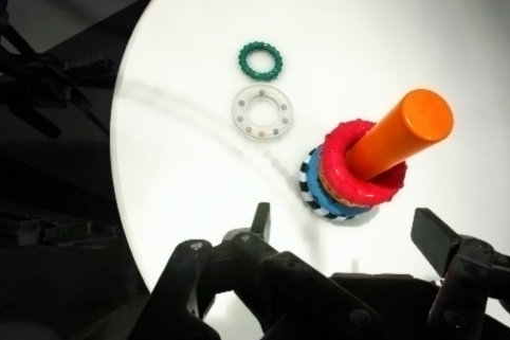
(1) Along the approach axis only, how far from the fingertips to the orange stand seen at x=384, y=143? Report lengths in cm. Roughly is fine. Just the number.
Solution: 5
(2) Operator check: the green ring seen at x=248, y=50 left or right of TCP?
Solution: left
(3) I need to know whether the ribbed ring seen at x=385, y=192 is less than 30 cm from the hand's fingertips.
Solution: yep
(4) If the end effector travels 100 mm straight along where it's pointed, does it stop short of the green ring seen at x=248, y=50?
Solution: yep
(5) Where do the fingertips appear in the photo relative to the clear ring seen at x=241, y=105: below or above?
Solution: below
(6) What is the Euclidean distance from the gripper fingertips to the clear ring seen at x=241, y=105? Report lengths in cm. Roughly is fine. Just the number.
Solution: 23
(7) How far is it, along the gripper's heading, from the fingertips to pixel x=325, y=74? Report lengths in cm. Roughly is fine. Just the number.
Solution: 28
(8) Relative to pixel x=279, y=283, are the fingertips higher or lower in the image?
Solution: higher
